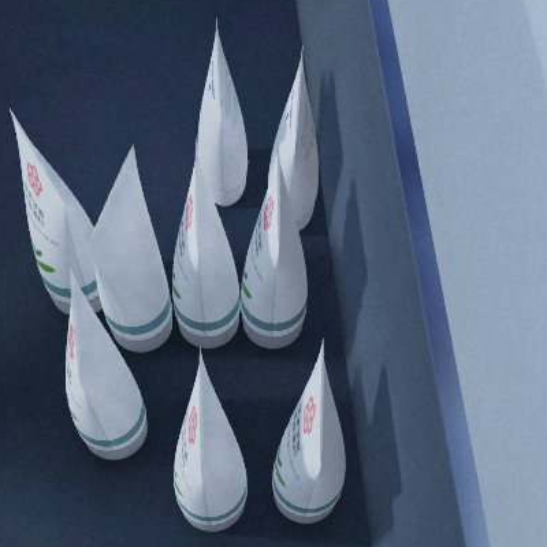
camera range to the white tube located at (312, 483)	47.0 centimeters
distance from camera to point (354, 416)	59.7 centimeters
depth to point (324, 142)	63.8 centimeters
point (268, 326) camera distance	58.5 centimeters
depth to point (365, 443)	56.0 centimeters
more distant: point (304, 145) or point (406, 279)	point (304, 145)
depth to point (363, 402)	55.8 centimeters
